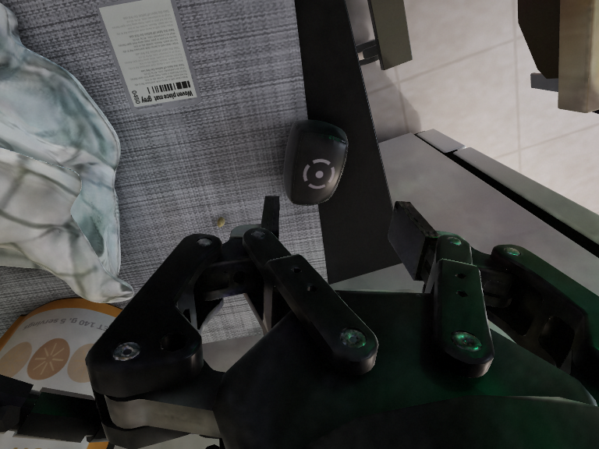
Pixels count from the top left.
Q1. I need to know which is nearer the camera, the point at <47, 30> or the point at <513, 319>. Reply in plain English.
A1. Of the point at <47, 30> and the point at <513, 319>, the one in front from the camera's view is the point at <513, 319>.

Q2. whats closer to the camera the point at <210, 295> or the point at <67, 307>
Reply in plain English.
A2. The nearer to the camera, of the point at <210, 295> and the point at <67, 307>, is the point at <210, 295>.

Q3. distance from camera to the point at <271, 394>? Give it in centimeters. Reply in plain English.
A3. Along the camera's viewing axis, the point at <271, 394> is 7 cm out.

Q4. How far away from the viewer does the point at <17, 345> sit? Give it in centimeters. Reply in plain English.
A4. Looking through the camera, the point at <17, 345> is about 28 cm away.

Q5. Estimate the distance from the camera to the point at <81, 325>. Give it in centimeters. Reply in plain English.
A5. The distance between the lens and the point at <81, 325> is 29 cm.

